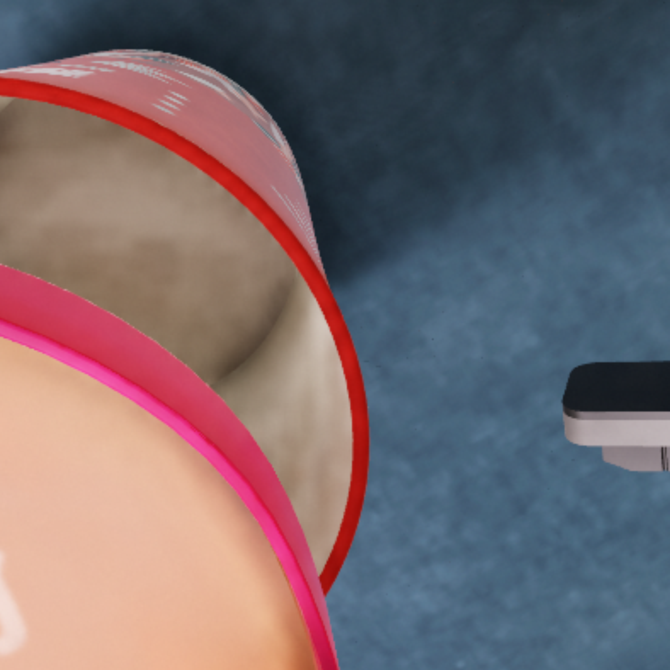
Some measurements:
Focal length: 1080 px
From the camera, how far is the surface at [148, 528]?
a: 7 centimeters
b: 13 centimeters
b: 13 centimeters

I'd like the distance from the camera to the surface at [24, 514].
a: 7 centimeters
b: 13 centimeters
b: 13 centimeters

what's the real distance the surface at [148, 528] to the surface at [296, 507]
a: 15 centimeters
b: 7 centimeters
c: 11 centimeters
b: 7 centimeters

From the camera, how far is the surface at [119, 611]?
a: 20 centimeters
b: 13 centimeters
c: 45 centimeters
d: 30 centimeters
b: 13 centimeters

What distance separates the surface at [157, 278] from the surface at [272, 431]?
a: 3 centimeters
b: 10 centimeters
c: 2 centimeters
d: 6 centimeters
d: 6 centimeters

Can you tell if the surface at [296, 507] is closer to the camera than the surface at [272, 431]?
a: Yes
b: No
a: Yes

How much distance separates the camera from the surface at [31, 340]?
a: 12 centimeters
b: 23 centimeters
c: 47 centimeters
a: 12 centimeters

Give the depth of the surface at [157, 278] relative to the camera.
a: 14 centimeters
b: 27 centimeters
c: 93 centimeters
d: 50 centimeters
b: 27 centimeters

